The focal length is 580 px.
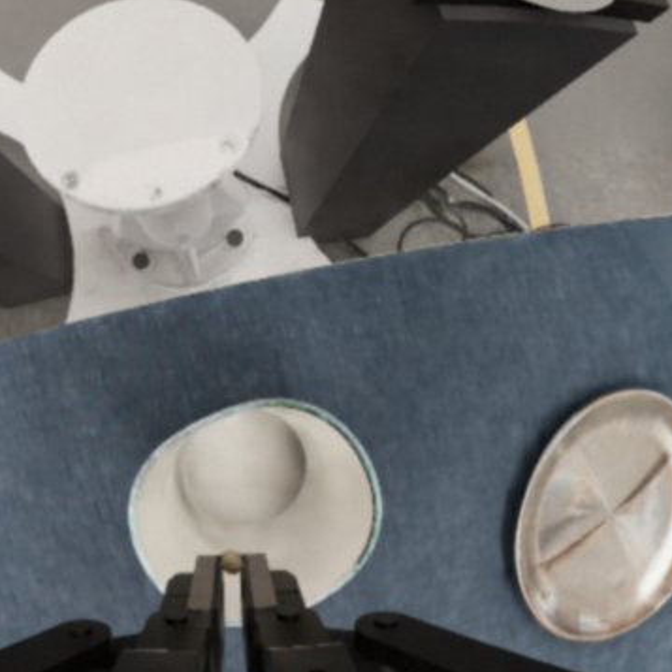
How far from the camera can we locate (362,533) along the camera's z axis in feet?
0.589

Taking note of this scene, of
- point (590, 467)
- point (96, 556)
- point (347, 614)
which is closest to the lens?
point (96, 556)

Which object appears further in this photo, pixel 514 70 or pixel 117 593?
pixel 514 70

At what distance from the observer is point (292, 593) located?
0.125 meters

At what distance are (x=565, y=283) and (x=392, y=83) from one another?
0.185 metres

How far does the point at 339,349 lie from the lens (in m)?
0.259

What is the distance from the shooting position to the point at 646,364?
293 mm

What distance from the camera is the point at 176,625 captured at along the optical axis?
96 mm

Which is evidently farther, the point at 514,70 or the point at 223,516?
the point at 514,70

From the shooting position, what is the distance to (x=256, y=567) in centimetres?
13.2

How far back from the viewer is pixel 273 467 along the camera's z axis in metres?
0.247

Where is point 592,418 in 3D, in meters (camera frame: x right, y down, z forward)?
(0.133, 0.039, 0.280)

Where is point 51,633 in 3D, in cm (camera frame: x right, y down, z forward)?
(-5.1, 5.4, 8.7)

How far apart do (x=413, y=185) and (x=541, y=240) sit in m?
0.405

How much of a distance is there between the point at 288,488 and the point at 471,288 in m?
0.126

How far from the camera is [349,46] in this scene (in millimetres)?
437

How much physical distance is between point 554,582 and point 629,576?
5.5 cm

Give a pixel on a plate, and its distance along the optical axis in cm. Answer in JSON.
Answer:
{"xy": [650, 503], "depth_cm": 29.2}
